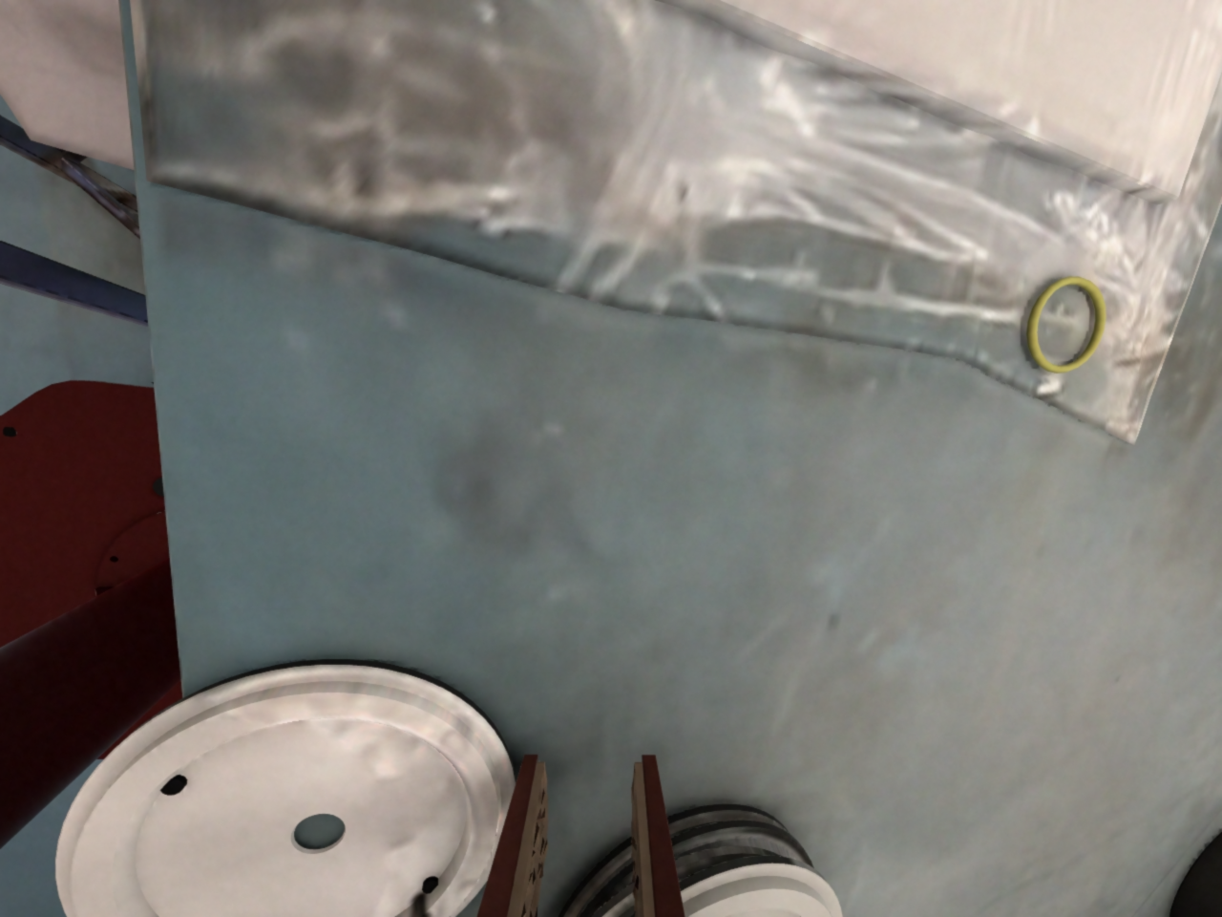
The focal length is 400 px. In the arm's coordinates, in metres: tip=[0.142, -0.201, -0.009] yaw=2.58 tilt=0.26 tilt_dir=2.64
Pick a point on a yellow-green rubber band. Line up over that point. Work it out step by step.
Yellow-green rubber band: at (1037, 353)
Going straight down, the gripper lands at: (581, 754)
Offset right in the picture ~ 0.146 m
Offset up in the picture ~ 0.115 m
Picture right, in the arm's axes = (cos(yaw), sin(yaw)) = (cos(2.58), sin(2.58)) = (-0.846, 0.533)
Picture up, in the arm's axes = (-sin(yaw), cos(yaw)) = (-0.533, -0.846)
Move = offset right * picture right + offset up * picture up = 0.146 * (-0.846, 0.533) + 0.115 * (-0.533, -0.846) = (-0.185, -0.019) m
New position = tip + move = (0.142, -0.201) + (-0.185, -0.019) = (-0.043, -0.220) m
Distance to move = sqrt((-0.185)**2 + (-0.019)**2) = 0.186 m
Already lined up (within 0.02 m)? 0.186 >= 0.02, so no
